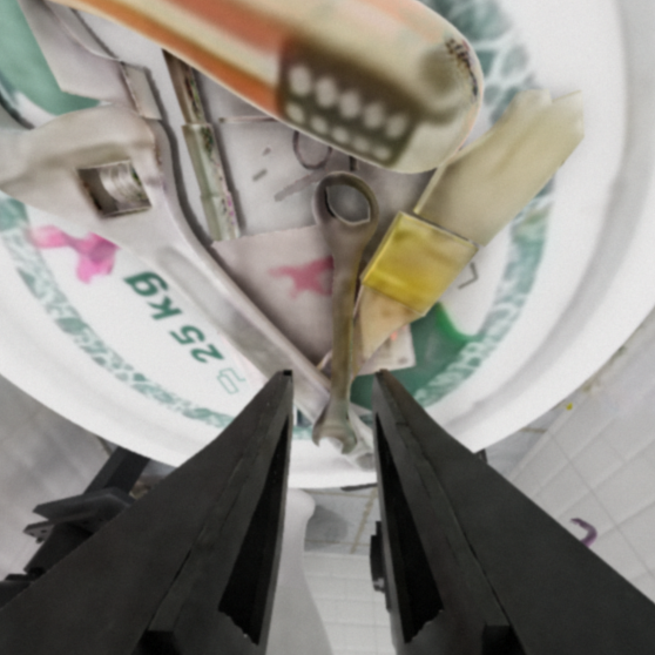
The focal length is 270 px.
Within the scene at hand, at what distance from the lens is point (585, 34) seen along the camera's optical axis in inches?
2.73

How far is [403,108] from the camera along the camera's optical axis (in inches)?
2.33

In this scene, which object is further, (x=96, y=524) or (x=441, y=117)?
(x=96, y=524)

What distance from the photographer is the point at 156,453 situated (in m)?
0.180

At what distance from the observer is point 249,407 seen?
0.068m

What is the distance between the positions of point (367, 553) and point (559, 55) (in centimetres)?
153.2

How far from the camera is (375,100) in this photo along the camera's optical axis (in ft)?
0.193

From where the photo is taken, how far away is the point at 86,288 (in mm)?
131

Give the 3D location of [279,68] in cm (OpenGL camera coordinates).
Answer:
(-1.0, 5.6, -5.7)

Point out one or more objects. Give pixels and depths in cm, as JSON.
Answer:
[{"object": "paintbrush", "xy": [524, 155], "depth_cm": 8.3}, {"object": "dark combination wrench", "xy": [353, 242], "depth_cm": 10.5}, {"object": "stepped metal cylinder", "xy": [207, 149], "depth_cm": 8.8}, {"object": "silver adjustable wrench", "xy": [62, 177], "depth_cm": 9.1}]

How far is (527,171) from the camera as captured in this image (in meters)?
0.086

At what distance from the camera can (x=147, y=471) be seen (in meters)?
0.865

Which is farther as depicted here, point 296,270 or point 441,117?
point 296,270

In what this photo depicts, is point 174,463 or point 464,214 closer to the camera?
point 464,214

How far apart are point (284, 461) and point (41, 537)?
78.7cm

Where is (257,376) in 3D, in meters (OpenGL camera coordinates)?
(-0.040, -0.028, -0.159)

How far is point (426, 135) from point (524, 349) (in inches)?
4.57

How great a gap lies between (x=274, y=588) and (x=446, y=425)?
0.128 metres
